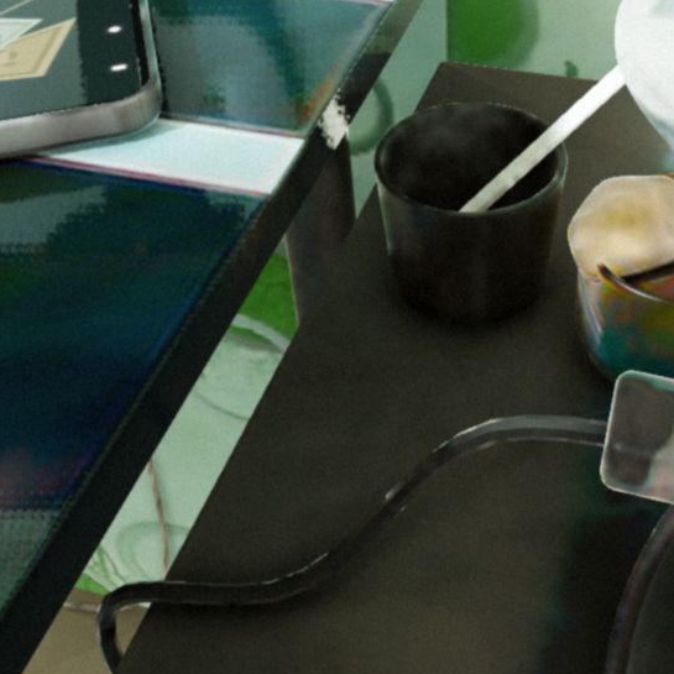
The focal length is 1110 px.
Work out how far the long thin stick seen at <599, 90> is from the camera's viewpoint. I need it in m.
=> 0.37
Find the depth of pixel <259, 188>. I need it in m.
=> 0.26
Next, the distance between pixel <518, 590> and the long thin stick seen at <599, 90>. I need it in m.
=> 0.17
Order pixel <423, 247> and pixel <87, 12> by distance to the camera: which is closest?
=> pixel <87, 12>
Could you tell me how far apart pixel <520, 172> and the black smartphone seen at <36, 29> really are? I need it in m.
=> 0.17
